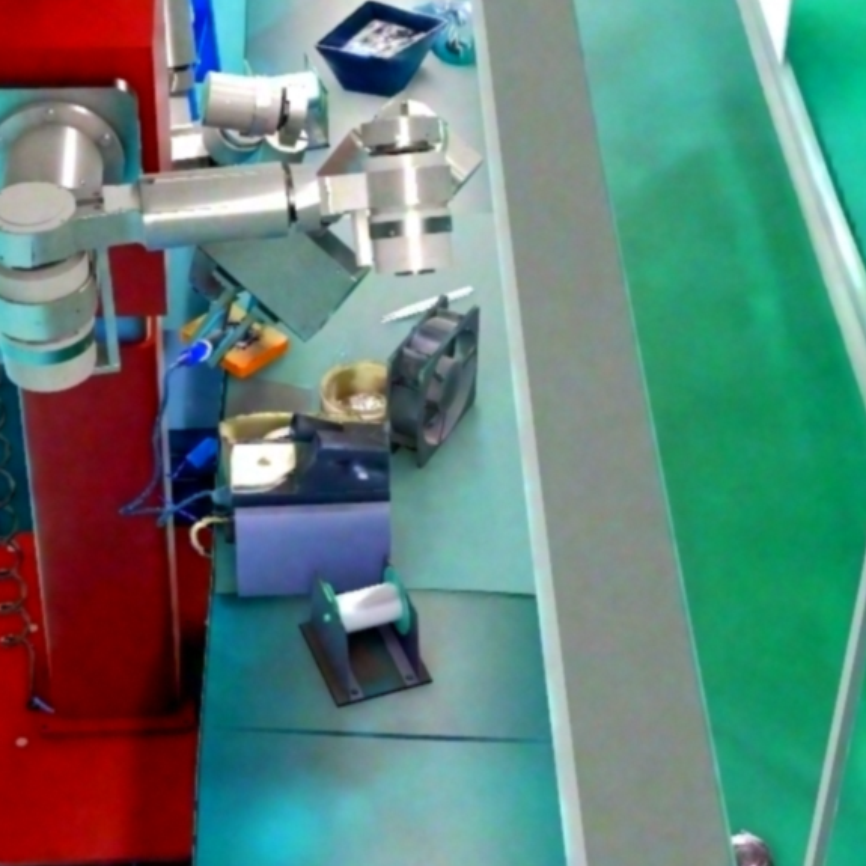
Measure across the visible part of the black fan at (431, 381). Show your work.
True size ≈ 16.1 cm
Opposite edges: (427, 462), (435, 302)
Apparent size = √((435 - 427)² + (462 - 302)²) = 160 px
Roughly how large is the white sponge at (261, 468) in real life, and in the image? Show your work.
True size ≈ 5.8 cm
Opposite edges: (232, 468), (295, 468)
Apparent size = 295 - 232 = 63 px
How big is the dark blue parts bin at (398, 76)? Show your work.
True size ≈ 11.8 cm
Opposite edges: (341, 20), (417, 69)
Apparent size = √((417 - 341)² + (69 - 20)²) = 90 px
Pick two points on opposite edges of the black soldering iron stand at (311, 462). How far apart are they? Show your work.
True size ≈ 8.4 cm
Opposite edges: (311, 415), (311, 504)
Apparent size = 504 - 415 = 89 px
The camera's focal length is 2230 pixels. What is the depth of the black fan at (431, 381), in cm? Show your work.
Distance = focal length · true size / apparent size = 2230 · 16.1 / 160 = 224.4 cm
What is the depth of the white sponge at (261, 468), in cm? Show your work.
Distance = focal length · true size / apparent size = 2230 · 5.8 / 63 = 205.3 cm
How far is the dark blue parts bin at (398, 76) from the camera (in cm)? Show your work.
Distance = focal length · true size / apparent size = 2230 · 11.8 / 90 = 292.4 cm
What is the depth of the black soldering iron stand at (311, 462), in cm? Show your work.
Distance = focal length · true size / apparent size = 2230 · 8.4 / 89 = 210.5 cm
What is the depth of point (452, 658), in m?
2.047
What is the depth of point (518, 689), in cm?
201.9
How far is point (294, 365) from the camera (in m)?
2.377
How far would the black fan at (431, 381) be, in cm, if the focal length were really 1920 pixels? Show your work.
Distance = focal length · true size / apparent size = 1920 · 16.1 / 160 = 193.2 cm
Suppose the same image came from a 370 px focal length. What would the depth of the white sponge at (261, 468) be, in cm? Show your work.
Distance = focal length · true size / apparent size = 370 · 5.8 / 63 = 34.1 cm
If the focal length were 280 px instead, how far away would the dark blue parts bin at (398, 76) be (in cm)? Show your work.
Distance = focal length · true size / apparent size = 280 · 11.8 / 90 = 36.7 cm
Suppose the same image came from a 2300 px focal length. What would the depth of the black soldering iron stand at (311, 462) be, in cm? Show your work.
Distance = focal length · true size / apparent size = 2300 · 8.4 / 89 = 217.1 cm
